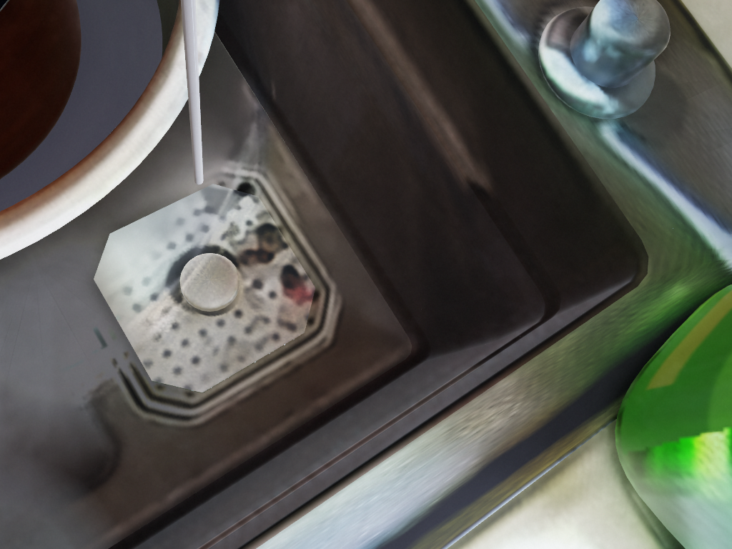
Input: Estimate the distance between the camera and the sink drain strainer at (191, 308). No need to be exact.
Output: about 39 centimetres
Input: Of the silver metal knob at (617, 50) and pixel (61, 339), which sits deeper in the scene?
Output: pixel (61, 339)
Input: From the camera's point of view, which is nearer: pixel (675, 292) or pixel (292, 358)?
Output: pixel (675, 292)
Input: How far is the sink drain strainer at (191, 308) from the silver metal knob at (617, 50)? No need to be exact.
Output: about 27 centimetres
Input: Tell me if pixel (92, 352) is nearer to the camera than 50 centimetres. (Y/N)
Output: Y
Input: Is pixel (564, 3) further away from the camera than pixel (503, 211)? (Y/N)
Output: N
Input: distance from camera to pixel (602, 390)? No need to be exact.
Output: about 20 centimetres
